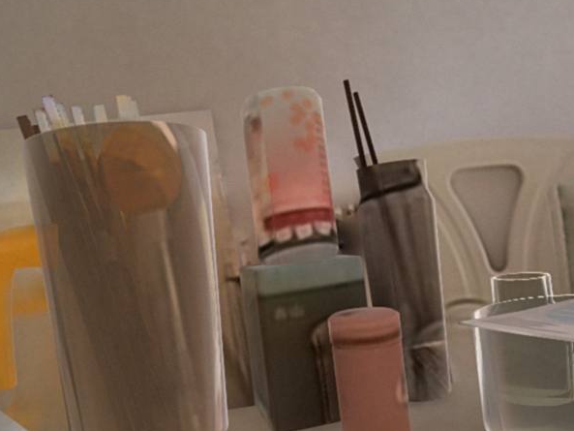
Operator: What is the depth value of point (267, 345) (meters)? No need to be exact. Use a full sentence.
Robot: The picture puts point (267, 345) at a depth of 0.33 meters.
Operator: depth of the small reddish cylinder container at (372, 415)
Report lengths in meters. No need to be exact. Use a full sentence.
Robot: Relative to the camera, the small reddish cylinder container at (372, 415) sits at a depth of 0.28 meters.
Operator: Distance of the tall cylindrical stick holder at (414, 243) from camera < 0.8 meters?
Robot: Yes
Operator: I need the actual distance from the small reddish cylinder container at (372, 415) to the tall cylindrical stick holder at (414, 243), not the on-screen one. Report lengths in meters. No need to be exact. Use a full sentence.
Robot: The real-world distance between the small reddish cylinder container at (372, 415) and the tall cylindrical stick holder at (414, 243) is approximately 0.13 meters.
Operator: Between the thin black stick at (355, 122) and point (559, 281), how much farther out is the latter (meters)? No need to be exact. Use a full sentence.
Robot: Along the optical axis, point (559, 281) is offset behind the thin black stick at (355, 122) by 0.10 meters.
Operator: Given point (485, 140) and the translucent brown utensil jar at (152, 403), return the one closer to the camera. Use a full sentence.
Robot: Between point (485, 140) and the translucent brown utensil jar at (152, 403), the one closer to the camera is the translucent brown utensil jar at (152, 403).
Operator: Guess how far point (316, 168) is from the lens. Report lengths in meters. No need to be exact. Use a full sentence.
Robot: Looking through the camera, point (316, 168) is about 0.35 meters away.
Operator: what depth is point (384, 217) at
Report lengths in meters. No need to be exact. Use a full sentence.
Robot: Point (384, 217) is at a depth of 0.37 meters.
